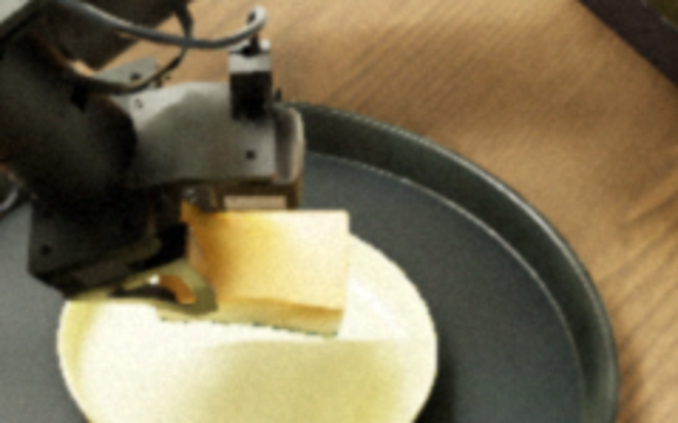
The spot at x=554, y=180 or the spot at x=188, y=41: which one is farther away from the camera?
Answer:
Looks like the spot at x=554, y=180.
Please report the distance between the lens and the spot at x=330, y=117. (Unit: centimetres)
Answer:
It's roughly 160 cm from the lens.
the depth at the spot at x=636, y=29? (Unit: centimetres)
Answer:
The camera is 167 cm from the spot at x=636, y=29.
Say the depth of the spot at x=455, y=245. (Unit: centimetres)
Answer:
About 157 cm from the camera.
